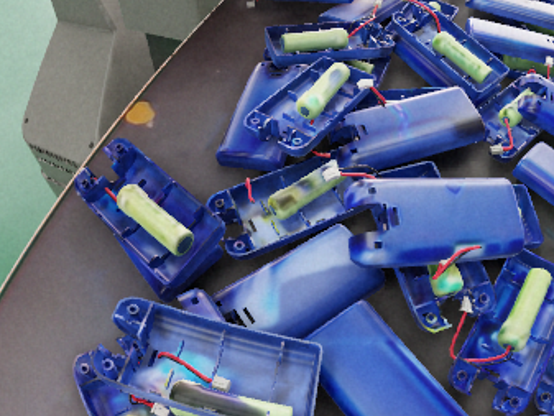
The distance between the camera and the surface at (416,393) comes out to 189 mm.
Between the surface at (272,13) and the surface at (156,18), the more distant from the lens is the surface at (156,18).
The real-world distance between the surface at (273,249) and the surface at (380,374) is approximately 87 mm.
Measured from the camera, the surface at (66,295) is 241 mm away.
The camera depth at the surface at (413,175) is 255 mm.
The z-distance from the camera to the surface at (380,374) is 197 mm.
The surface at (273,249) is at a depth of 248 mm.
